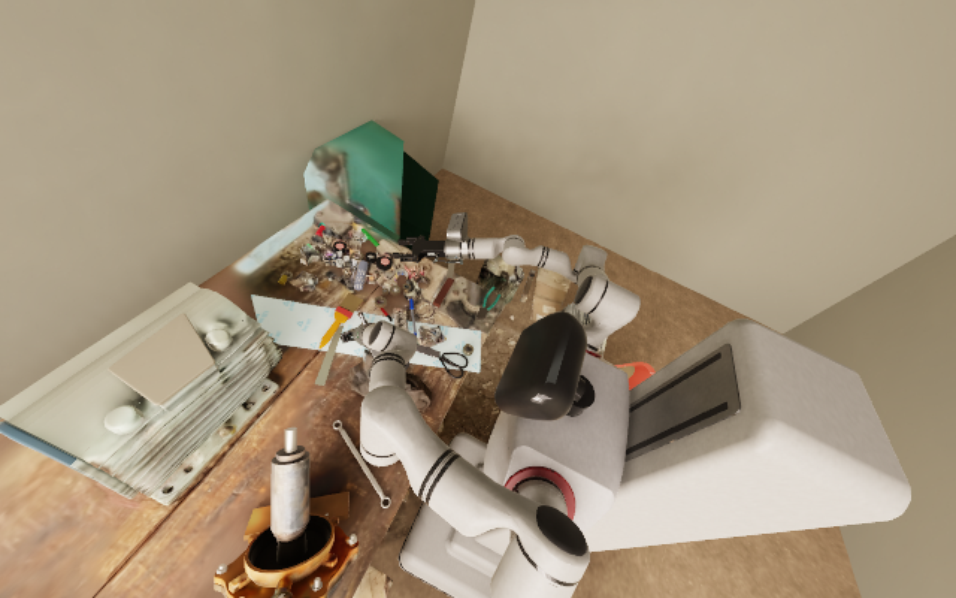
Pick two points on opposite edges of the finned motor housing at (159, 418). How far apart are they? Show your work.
True size ≈ 31.2 cm
Endpoints: (104, 336), (197, 475)
Apparent size = sqrt((197 - 104)^2 + (475 - 336)^2) = 167 px
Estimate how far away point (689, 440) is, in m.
0.426
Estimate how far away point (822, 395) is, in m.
0.377
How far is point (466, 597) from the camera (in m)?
1.117
